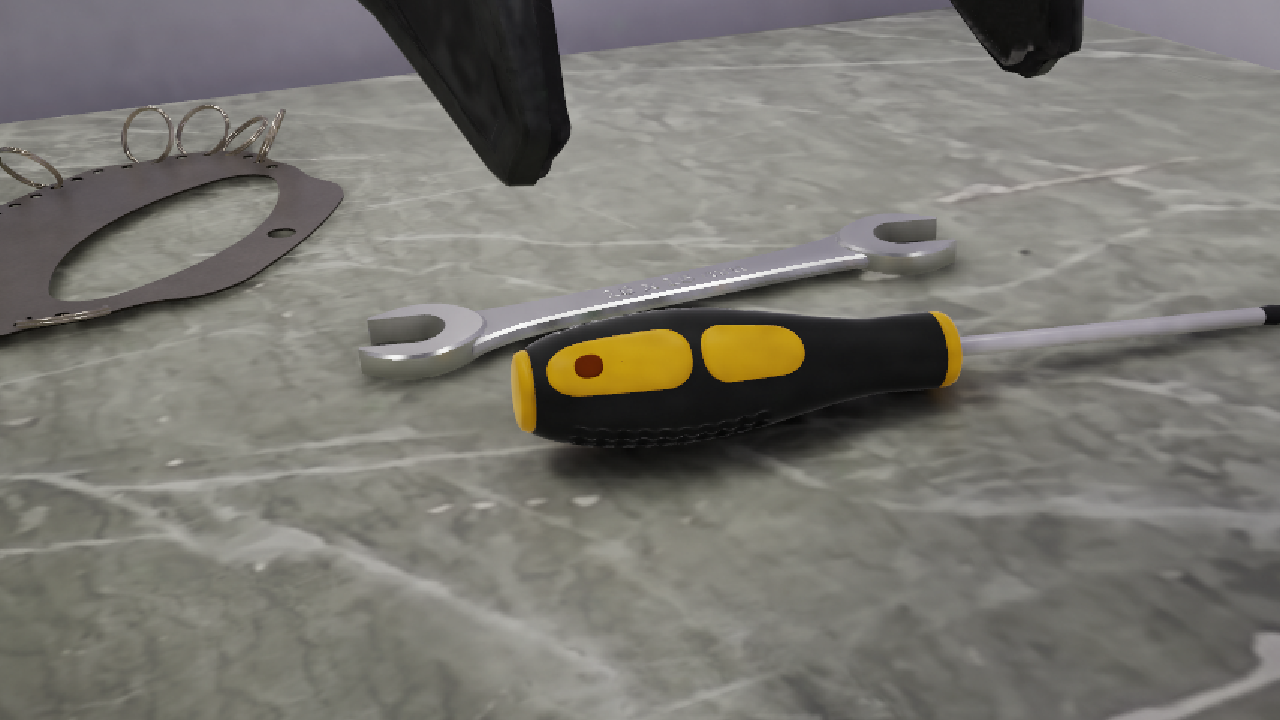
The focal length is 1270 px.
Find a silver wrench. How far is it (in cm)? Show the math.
Pixel: (843, 247)
Opposite edges: (359, 353), (941, 239)
Size in the image = sqrt((941 - 359)**2 + (353 - 239)**2) = 593 px
Actual size ~ 16.4 cm
Depth = focal length * actual size / size in the image = 1270 * 16.4 / 593 = 35.1 cm
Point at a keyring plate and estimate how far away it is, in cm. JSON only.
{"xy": [30, 244], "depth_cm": 40.0}
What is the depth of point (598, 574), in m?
0.24
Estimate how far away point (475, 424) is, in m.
0.29
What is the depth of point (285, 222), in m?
0.42
